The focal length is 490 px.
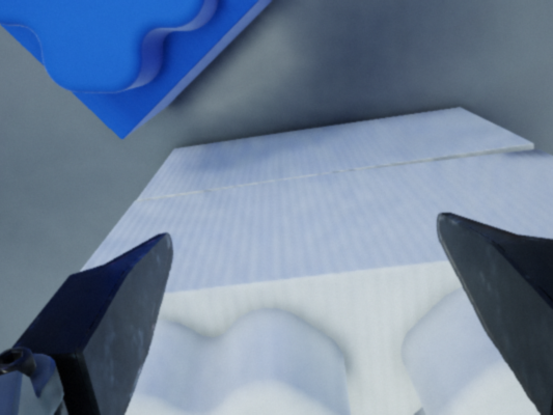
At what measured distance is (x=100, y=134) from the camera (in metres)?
0.504

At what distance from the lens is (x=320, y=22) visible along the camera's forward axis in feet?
1.523

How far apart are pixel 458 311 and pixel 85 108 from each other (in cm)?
41.9

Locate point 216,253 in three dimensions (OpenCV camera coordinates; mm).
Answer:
(-33, 25, 263)

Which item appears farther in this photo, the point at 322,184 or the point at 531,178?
the point at 322,184

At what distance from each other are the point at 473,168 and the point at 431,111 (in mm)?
181

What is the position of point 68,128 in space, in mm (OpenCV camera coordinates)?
(-215, -82, 501)

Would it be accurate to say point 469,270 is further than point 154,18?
No

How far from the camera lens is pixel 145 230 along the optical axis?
1.016ft

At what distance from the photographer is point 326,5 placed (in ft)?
1.505

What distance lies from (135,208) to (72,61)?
0.115 metres

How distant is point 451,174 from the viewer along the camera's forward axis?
32.6cm

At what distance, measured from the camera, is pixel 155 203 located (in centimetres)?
35.8

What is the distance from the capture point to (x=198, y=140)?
50.6cm

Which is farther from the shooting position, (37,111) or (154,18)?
(37,111)

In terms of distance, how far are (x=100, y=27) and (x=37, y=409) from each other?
0.257 meters

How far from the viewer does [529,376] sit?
84 millimetres
